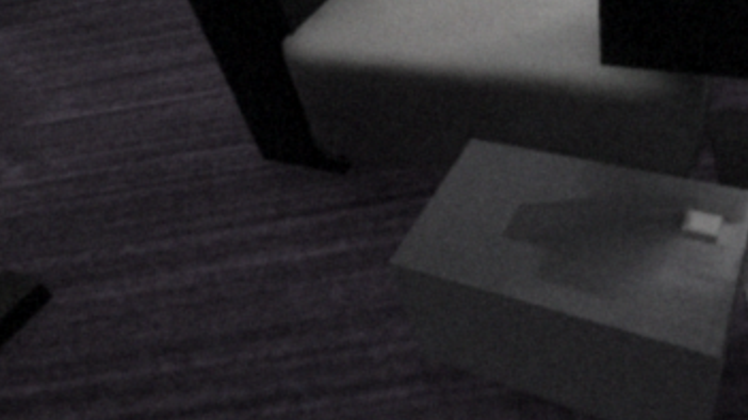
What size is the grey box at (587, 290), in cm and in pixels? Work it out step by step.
Real size ≈ 28.2 cm
Edge pixels: (398, 249), (733, 323)
Apparent size = √((733 − 398)² + (323 − 249)²) = 343 px
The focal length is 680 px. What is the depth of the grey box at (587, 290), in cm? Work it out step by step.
Distance = focal length × real size / apparent size = 680 × 28.2 / 343 = 55.9 cm
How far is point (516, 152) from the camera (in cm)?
68.3
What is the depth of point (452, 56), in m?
0.70
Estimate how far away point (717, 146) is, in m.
0.85
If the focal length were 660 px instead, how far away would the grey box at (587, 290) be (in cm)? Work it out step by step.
Distance = focal length × real size / apparent size = 660 × 28.2 / 343 = 54.3 cm
